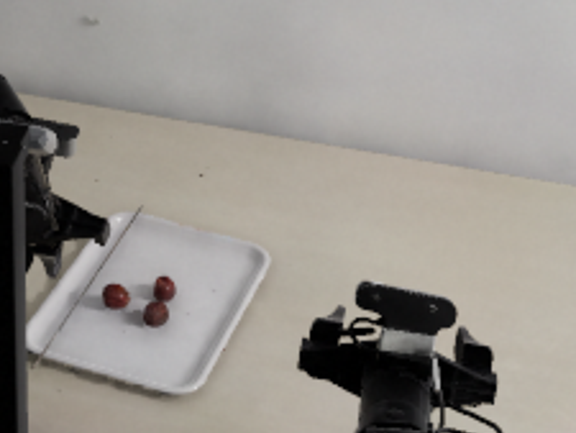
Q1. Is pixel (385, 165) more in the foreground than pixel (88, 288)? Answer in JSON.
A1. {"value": false}

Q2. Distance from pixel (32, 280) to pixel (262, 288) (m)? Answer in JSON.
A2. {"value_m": 0.25}

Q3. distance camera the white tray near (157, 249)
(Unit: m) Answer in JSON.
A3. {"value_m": 1.75}

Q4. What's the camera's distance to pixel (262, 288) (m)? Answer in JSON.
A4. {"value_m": 1.71}

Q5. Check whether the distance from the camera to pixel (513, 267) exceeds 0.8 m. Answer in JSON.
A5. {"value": true}

